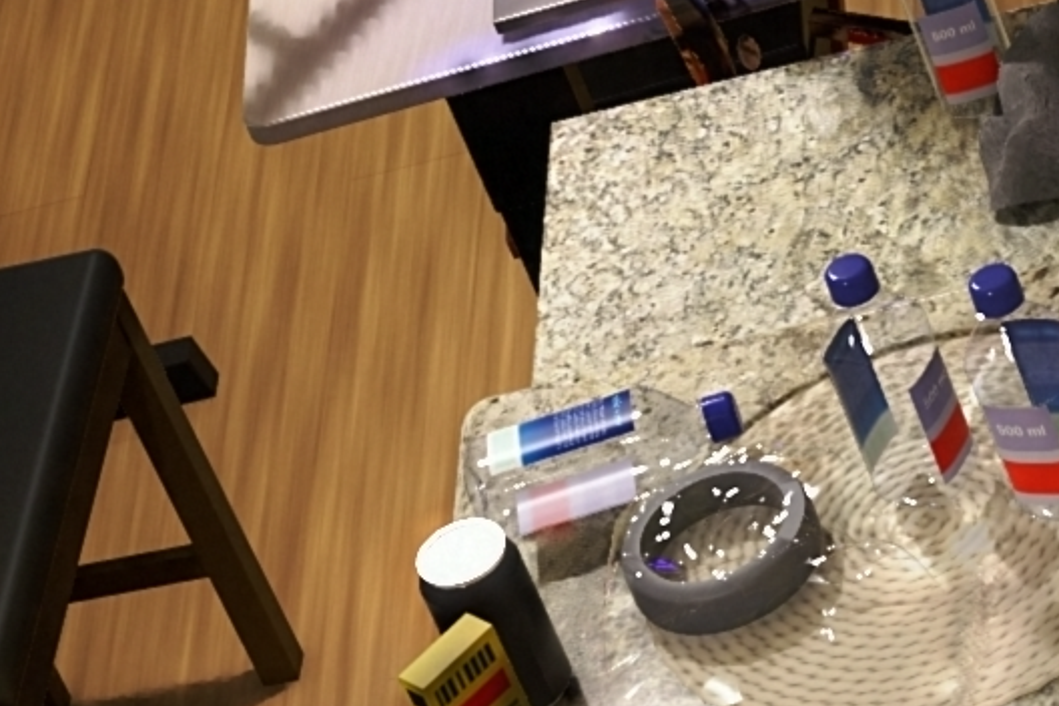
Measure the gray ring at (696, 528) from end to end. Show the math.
Actual size ≈ 17.0 cm
Edge pixels: (601, 633), (844, 512)
Apparent size = √((844 - 601)² + (633 - 512)²) = 271 px
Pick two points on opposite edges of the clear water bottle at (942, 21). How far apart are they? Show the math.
Actual size ≈ 6.1 cm
Edge pixels: (912, 32), (994, 3)
Apparent size = √((994 - 912)² + (32 - 3)²) = 87 px
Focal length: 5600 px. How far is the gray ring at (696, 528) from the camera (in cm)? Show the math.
Depth = focal length · actual size / apparent size = 5600 · 17.0 / 271 = 351.3 cm
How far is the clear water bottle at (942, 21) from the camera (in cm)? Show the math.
Depth = focal length · actual size / apparent size = 5600 · 6.1 / 87 = 392.6 cm
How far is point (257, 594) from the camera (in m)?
5.095
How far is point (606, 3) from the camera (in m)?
4.264
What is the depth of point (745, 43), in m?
4.221
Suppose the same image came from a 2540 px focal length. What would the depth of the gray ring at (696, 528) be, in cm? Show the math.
Depth = focal length · actual size / apparent size = 2540 · 17.0 / 271 = 159.3 cm
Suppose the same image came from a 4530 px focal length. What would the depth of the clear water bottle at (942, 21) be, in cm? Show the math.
Depth = focal length · actual size / apparent size = 4530 · 6.1 / 87 = 317.6 cm
